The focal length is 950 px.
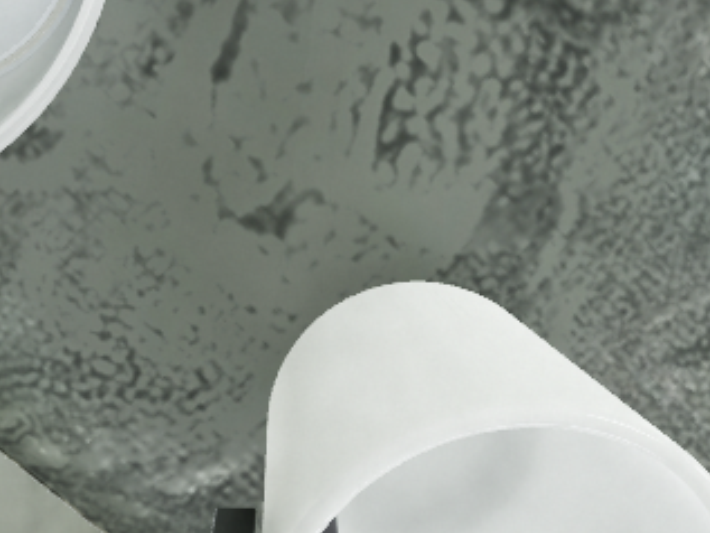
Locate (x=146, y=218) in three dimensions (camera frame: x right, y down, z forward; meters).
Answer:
(-0.055, -0.013, 0.250)

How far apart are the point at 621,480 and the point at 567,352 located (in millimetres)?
91

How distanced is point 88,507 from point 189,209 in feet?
0.30

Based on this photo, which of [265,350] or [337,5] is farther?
[265,350]

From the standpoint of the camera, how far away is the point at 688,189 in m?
0.27

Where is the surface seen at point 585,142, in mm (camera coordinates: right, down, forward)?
(62, -33, 261)

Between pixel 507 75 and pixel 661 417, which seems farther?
pixel 661 417

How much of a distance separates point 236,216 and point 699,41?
130mm

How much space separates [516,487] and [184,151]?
0.390ft

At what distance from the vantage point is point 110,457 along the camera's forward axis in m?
0.27

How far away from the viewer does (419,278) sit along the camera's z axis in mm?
264

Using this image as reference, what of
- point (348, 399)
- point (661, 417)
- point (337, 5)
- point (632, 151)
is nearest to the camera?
point (348, 399)

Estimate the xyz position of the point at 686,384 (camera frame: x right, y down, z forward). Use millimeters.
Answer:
(97, 35, 284)

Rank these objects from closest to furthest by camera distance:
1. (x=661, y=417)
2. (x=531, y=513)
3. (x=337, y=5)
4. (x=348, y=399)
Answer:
(x=348, y=399) < (x=531, y=513) < (x=337, y=5) < (x=661, y=417)

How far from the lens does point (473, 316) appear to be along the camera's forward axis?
0.19 metres

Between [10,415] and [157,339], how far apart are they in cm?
4.7

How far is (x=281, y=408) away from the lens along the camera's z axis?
0.638ft

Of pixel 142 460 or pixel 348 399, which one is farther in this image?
pixel 142 460

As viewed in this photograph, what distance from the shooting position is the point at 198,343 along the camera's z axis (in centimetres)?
26.1

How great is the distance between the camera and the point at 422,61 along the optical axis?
0.25m

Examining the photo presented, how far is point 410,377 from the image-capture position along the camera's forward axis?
157mm

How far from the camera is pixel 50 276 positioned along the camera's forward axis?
0.25 m

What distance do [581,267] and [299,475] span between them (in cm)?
14.2
